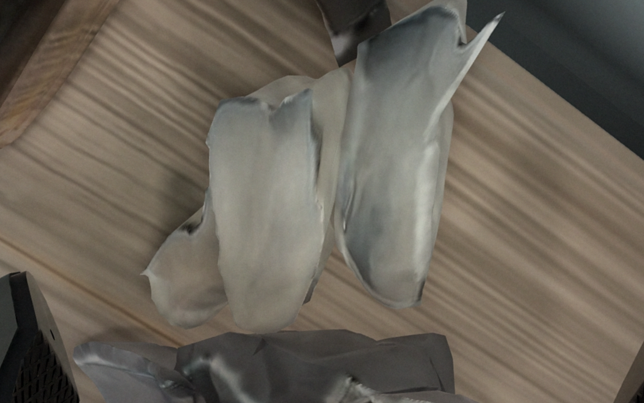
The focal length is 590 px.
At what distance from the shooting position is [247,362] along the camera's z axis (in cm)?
17.3

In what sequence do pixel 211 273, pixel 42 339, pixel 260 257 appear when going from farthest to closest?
pixel 211 273 > pixel 260 257 > pixel 42 339

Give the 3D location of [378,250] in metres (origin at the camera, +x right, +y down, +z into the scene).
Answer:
(0.016, 0.014, 0.171)

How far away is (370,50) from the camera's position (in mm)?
169

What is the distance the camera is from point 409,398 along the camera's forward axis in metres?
0.16

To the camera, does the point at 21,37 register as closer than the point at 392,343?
Yes

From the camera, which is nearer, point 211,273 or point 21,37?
point 21,37

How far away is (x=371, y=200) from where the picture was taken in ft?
0.55

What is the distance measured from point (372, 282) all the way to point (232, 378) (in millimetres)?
50

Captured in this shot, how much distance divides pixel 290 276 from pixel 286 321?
25mm

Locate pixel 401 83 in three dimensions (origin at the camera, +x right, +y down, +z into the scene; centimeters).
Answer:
(2.3, -3.4, 16.9)

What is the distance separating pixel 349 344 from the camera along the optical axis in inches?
7.73

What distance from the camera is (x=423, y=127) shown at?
16.7 cm

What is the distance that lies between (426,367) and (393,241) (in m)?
0.05

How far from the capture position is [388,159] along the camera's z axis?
167 mm

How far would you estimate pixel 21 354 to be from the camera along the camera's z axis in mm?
83

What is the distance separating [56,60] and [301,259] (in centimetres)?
9.8

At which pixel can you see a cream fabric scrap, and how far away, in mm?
(262, 220), 161 mm
